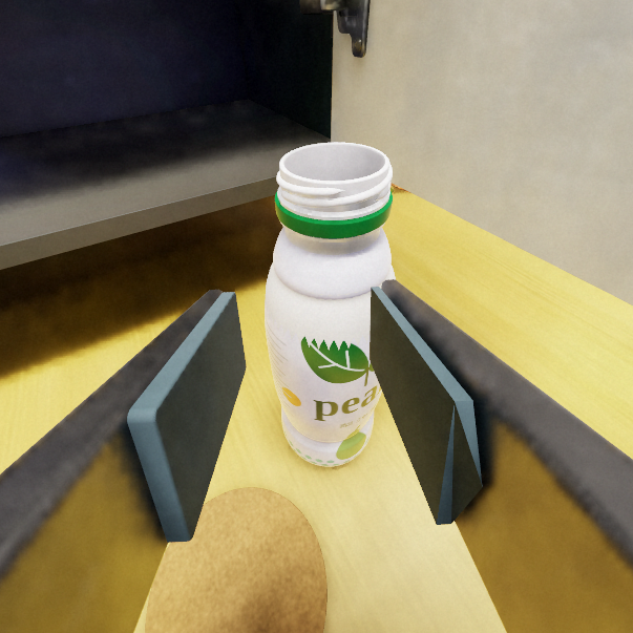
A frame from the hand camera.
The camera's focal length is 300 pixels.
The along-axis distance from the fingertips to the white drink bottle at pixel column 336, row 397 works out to 2in.
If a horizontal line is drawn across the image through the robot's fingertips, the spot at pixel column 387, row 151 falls above it.
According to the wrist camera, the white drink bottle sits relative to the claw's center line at 2in down.
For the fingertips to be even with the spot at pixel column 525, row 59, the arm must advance 4in.
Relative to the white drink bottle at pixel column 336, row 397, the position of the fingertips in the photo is higher.
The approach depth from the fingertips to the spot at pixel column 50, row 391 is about 6in.
